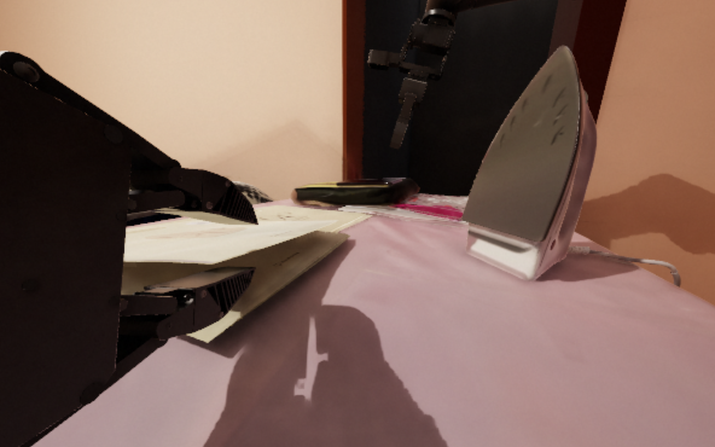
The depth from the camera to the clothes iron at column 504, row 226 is 28.0 centimeters.
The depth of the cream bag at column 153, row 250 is 19.7 centimeters.
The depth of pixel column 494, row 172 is 30.7 centimeters.
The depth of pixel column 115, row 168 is 6.4 centimeters.
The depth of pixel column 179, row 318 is 10.2 centimeters.
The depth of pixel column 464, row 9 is 50.7 centimeters.
